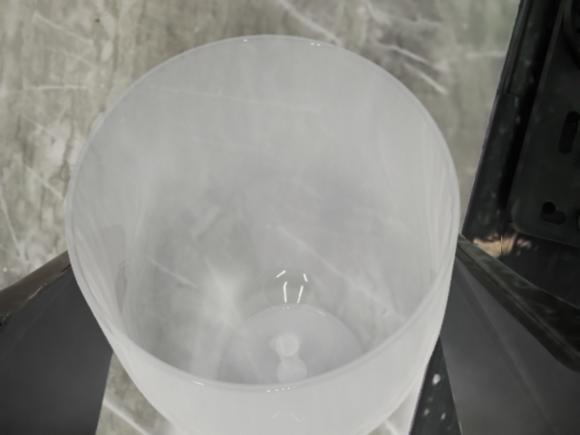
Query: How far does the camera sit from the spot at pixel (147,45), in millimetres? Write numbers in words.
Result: two hundred ninety-seven millimetres
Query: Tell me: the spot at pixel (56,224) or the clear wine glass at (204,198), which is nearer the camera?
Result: the clear wine glass at (204,198)
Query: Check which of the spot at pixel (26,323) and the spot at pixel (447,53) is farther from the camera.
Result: the spot at pixel (447,53)
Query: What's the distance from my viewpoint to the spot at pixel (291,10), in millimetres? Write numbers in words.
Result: two hundred eighty-eight millimetres
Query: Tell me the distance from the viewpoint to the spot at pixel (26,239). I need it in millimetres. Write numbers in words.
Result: three hundred seven millimetres
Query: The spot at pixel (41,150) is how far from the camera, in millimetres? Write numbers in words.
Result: three hundred five millimetres
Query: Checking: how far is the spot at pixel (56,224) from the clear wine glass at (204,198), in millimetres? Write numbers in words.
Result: one hundred seventy-two millimetres
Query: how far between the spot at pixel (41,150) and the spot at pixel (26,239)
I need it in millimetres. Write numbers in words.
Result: forty-seven millimetres
